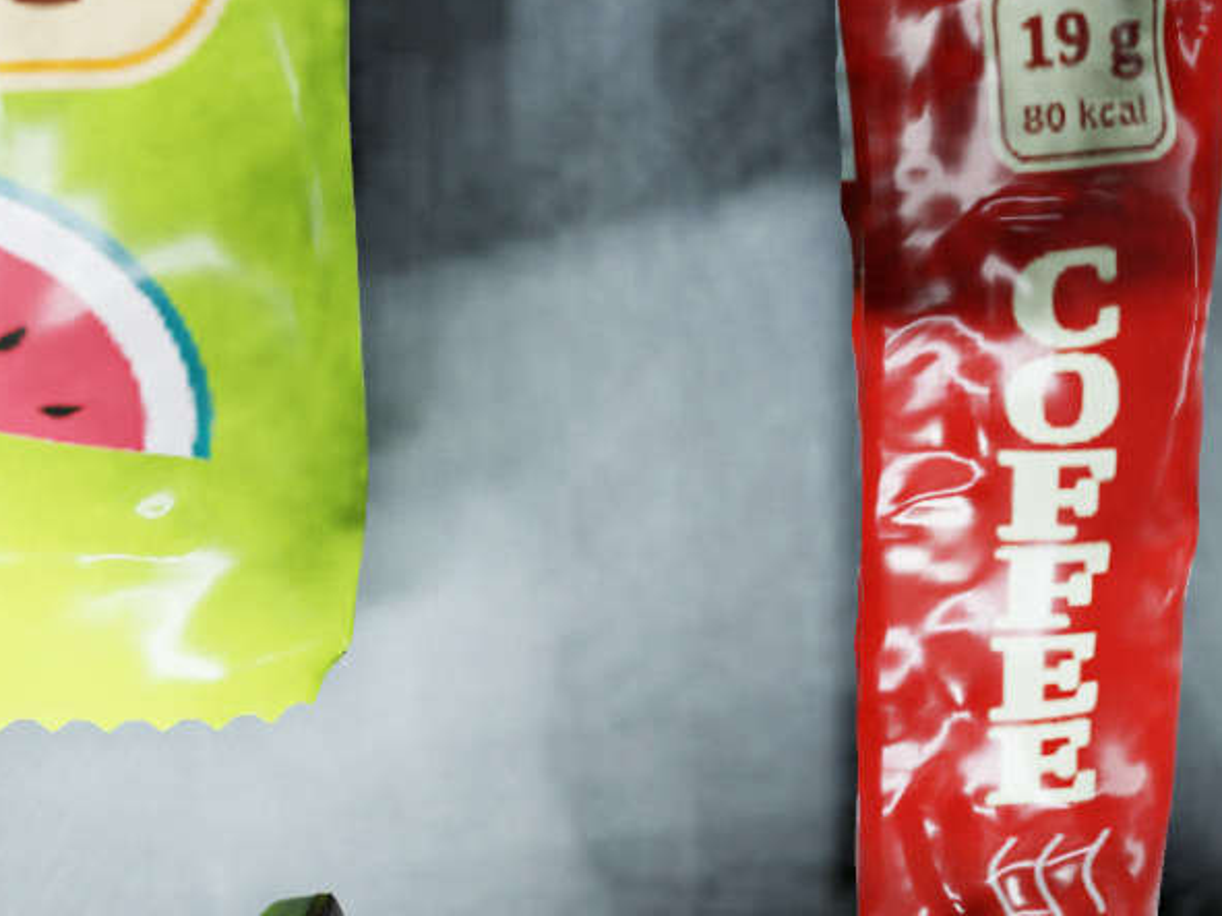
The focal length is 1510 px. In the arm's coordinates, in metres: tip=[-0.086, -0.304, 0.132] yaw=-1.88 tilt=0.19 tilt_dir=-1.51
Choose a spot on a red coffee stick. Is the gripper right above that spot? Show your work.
Red coffee stick: pixel (987, 317)
Going straight down, the gripper lands at: (701, 653)
Error right in the image ~ 0.019 m
Error up in the image ~ 0.036 m
Image right, in the arm's axes = (cos(yaw), sin(yaw)) = (cos(-1.88), sin(-1.88)) = (-0.304, -0.953)
Image up, in the arm's axes = (-sin(yaw), cos(yaw)) = (0.953, -0.304)
Move = error right * image right + error up * image up = 0.019 * (-0.304, -0.953) + 0.036 * (0.953, -0.304) = (0.029, -0.029) m
New position = tip + move = (-0.086, -0.304) + (0.029, -0.029) = (-0.057, -0.333) m
Distance to move = sqrt(0.029**2 + (-0.029)**2) = 0.041 m
Lined up (within 0.02 m)? 0.041 >= 0.02, so no
